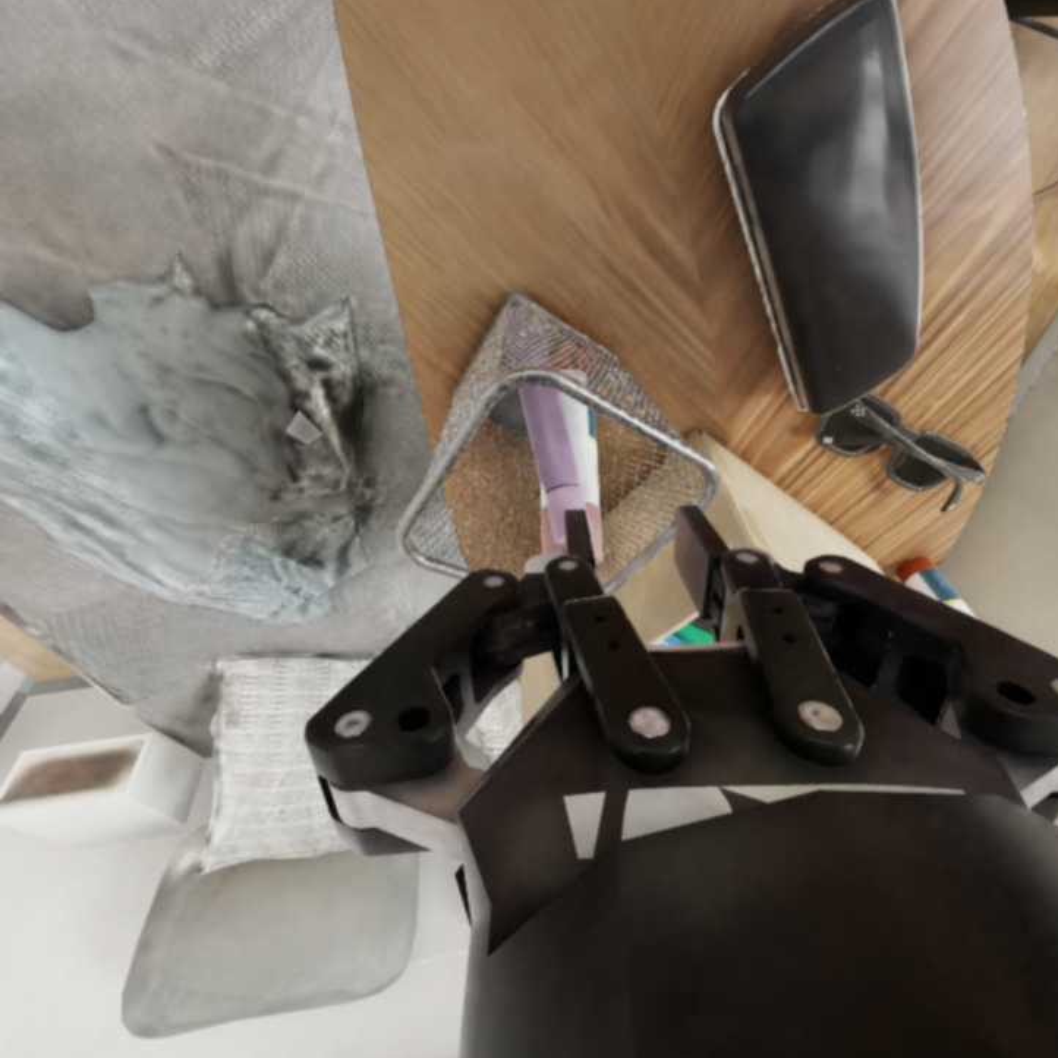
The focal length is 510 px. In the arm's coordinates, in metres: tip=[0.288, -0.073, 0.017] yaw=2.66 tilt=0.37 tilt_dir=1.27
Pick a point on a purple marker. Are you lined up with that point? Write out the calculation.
Purple marker: at (559, 468)
Where the gripper would land: (589, 389)
Error right in the picture ≈ -0.020 m
Error up in the picture ≈ -0.006 m
Picture right, in the arm's axes = (cos(yaw), sin(yaw)) = (cos(2.66), sin(2.66)) = (-0.886, 0.463)
Picture up, in the arm's axes = (-sin(yaw), cos(yaw)) = (-0.463, -0.886)
Move = error right * picture right + error up * picture up = -0.020 * (-0.886, 0.463) + (-0.006) * (-0.463, -0.886) = (0.020, -0.004) m
Target = tip + move = (0.288, -0.073) + (0.020, -0.004) = (0.308, -0.077) m
Length of the move = sqrt(0.020^2 + (-0.004)^2) = 0.02040 m
Lined up (within 0.02 m)? 0.02040 >= 0.02, so no
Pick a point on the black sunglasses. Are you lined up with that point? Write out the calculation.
Black sunglasses: at (857, 422)
Where the gripper would land: (589, 389)
Error right in the picture ≈ 0.173 m
Error up in the picture ≈ -0.054 m
Picture right, in the arm's axes = (cos(yaw), sin(yaw)) = (cos(2.66), sin(2.66)) = (-0.886, 0.463)
Picture up, in the arm's axes = (-sin(yaw), cos(yaw)) = (-0.463, -0.886)
Move = error right * picture right + error up * picture up = 0.173 * (-0.886, 0.463) + (-0.054) * (-0.463, -0.886) = (-0.128, 0.128) m
Target = tip + move = (0.288, -0.073) + (-0.128, 0.128) = (0.160, 0.055) m
Length of the move = sqrt((-0.128)^2 + 0.128^2) = 0.181 m
Lined up (within 0.02 m)? 0.181 >= 0.02, so no
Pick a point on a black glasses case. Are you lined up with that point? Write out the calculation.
Black glasses case: at (805, 163)
Where the gripper would land: (589, 389)
Error right in the picture ≈ 0.074 m
Error up in the picture ≈ 0.086 m
Picture right, in the arm's axes = (cos(yaw), sin(yaw)) = (cos(2.66), sin(2.66)) = (-0.886, 0.463)
Picture up, in the arm's axes = (-sin(yaw), cos(yaw)) = (-0.463, -0.886)
Move = error right * picture right + error up * picture up = 0.074 * (-0.886, 0.463) + 0.086 * (-0.463, -0.886) = (-0.105, -0.042) m
Target = tip + move = (0.288, -0.073) + (-0.105, -0.042) = (0.183, -0.115) m
Length of the move = sqrt((-0.105)^2 + (-0.042)^2) = 0.113 m
Lined up (within 0.02 m)? 0.113 >= 0.02, so no
